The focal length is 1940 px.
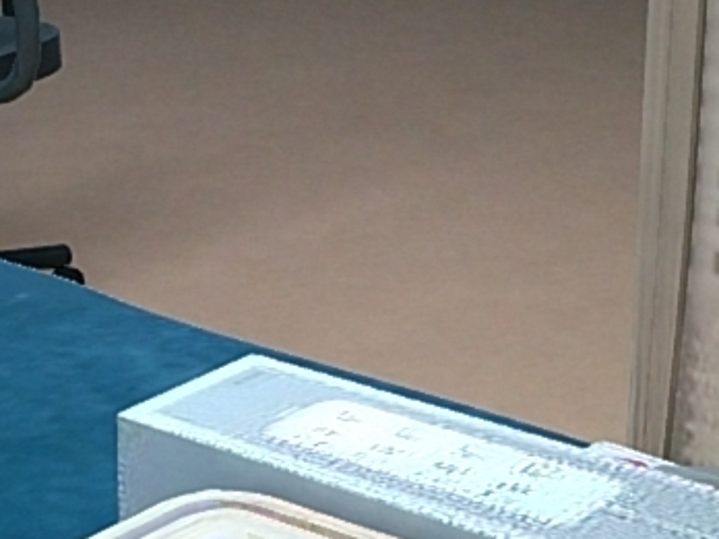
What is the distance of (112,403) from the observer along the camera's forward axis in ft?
2.843

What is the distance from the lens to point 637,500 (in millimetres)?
628

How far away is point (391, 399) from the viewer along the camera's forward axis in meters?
0.711

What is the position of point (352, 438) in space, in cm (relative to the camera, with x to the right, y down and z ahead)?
(-0.3, 5.9, 67.7)

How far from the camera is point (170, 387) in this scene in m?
0.885

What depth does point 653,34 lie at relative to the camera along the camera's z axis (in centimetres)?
82.7

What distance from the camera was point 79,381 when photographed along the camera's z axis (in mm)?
893

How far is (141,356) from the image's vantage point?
0.923 meters

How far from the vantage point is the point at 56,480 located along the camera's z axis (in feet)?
2.589

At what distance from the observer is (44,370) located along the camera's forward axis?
2.970ft
